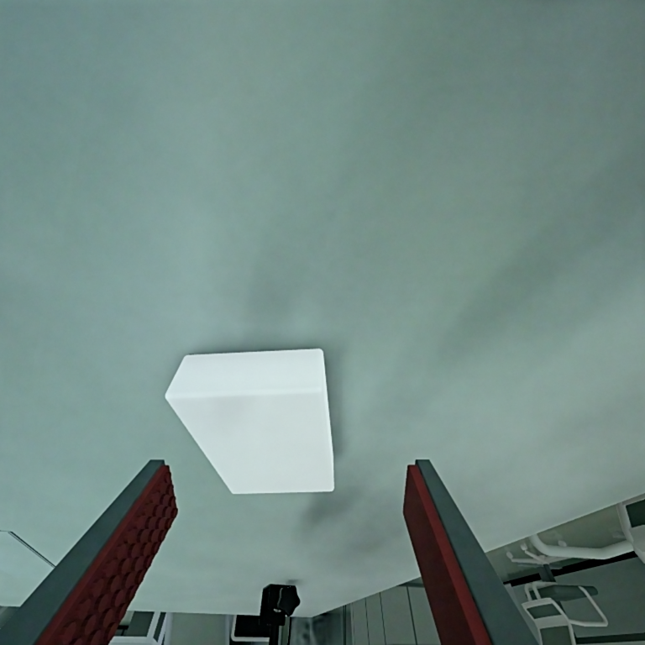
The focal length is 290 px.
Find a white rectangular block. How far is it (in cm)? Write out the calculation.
Location: (285, 431)
Edges: (185, 426), (329, 419)
Apparent span = √((329 - 185)² + (426 - 419)²) = 144 px
Physical span ≈ 6.6 cm
Distance from the camera = focal length × physical span / apparent span = 290 × 6.6 / 144 = 13.3 cm
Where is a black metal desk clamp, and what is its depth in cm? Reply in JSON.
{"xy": [277, 596], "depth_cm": 50.6}
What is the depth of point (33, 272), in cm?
10.9
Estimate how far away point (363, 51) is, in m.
0.070
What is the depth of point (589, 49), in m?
0.069
